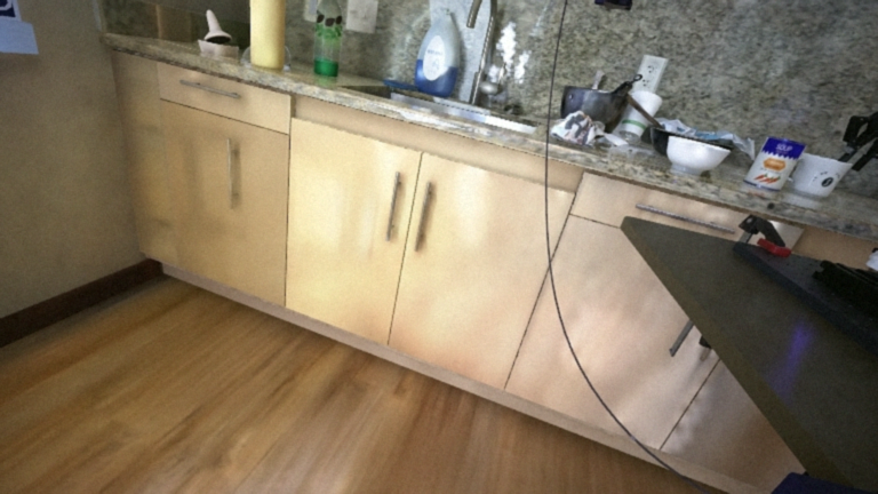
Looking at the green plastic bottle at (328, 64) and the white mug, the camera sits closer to the white mug.
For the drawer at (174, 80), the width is 4.2 inches.
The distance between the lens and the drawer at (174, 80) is 44.3 inches.
